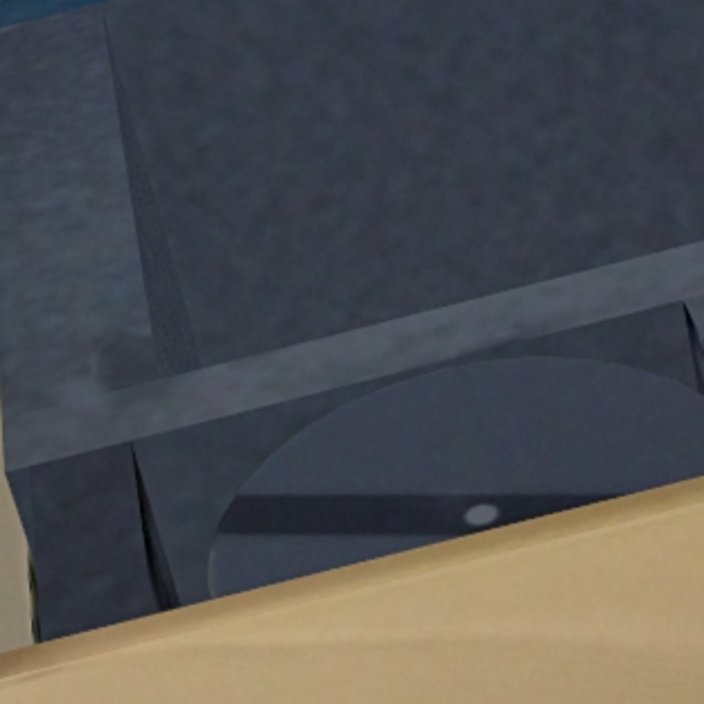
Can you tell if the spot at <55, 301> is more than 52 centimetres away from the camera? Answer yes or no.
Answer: no
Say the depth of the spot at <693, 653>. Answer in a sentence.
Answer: From the viewpoint of this photo, the spot at <693, 653> is 14.9 centimetres away.
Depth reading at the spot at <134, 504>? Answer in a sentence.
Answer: The camera is separated from the spot at <134, 504> by 23.8 centimetres.
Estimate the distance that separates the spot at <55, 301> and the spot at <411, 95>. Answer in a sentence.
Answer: As the crow flies, the spot at <55, 301> to the spot at <411, 95> is 9.0 centimetres.
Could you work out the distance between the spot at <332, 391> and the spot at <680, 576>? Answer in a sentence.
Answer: The spot at <680, 576> lies at a distance from the spot at <332, 391> of about 8.4 centimetres.
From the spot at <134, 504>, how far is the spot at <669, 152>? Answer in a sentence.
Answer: The real-world distance between the spot at <134, 504> and the spot at <669, 152> is approximately 14.2 centimetres.
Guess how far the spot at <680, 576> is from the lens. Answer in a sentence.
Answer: The camera's distance to the spot at <680, 576> comes out to 16.7 centimetres.
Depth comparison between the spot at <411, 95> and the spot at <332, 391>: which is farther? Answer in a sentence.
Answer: Of the spot at <411, 95> and the spot at <332, 391>, the more distant from the viewpoint is the spot at <411, 95>.
